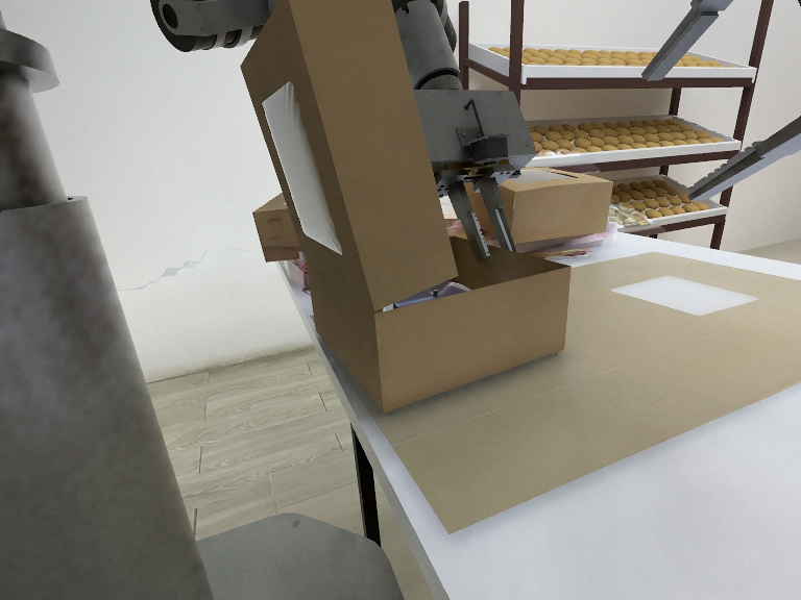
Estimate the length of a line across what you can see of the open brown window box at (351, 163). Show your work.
Real span: about 25.4 cm
Endpoints: (261, 30), (494, 373)
Span in the image = sqrt((494 - 261)^2 + (373 - 30)^2) = 415 px
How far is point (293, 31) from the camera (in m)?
0.18
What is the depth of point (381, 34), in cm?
19.5
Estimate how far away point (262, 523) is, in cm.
68.0
